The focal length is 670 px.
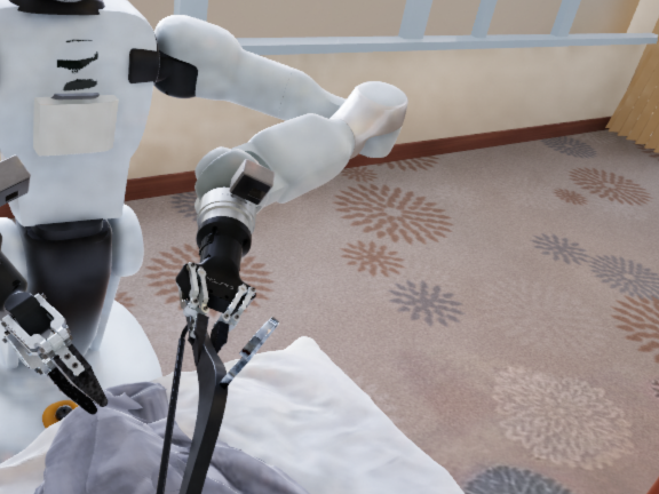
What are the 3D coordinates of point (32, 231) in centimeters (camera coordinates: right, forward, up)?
(-52.2, 115.6, 2.7)

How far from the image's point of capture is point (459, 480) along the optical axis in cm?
187.0

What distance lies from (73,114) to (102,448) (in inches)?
19.21

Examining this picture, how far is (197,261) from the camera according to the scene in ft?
8.370

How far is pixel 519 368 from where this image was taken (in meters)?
2.361

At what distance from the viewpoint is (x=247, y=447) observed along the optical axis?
1.045 m

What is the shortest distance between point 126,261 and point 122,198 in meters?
0.129

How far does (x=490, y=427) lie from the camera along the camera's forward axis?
2.080 metres

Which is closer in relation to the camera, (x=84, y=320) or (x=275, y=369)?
(x=275, y=369)

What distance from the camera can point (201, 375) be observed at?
0.664 meters

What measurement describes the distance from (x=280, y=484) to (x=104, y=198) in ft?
1.931

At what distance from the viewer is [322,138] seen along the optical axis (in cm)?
100.8

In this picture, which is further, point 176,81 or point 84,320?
point 84,320

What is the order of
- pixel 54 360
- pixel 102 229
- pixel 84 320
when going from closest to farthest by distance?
pixel 54 360 → pixel 102 229 → pixel 84 320

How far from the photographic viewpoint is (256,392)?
3.767ft

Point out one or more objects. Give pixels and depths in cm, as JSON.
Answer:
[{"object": "black clothes hanger", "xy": [209, 408], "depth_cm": 60.2}]

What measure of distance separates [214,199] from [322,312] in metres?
1.619

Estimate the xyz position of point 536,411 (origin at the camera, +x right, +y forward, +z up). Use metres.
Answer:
(0.663, 2.185, -0.530)
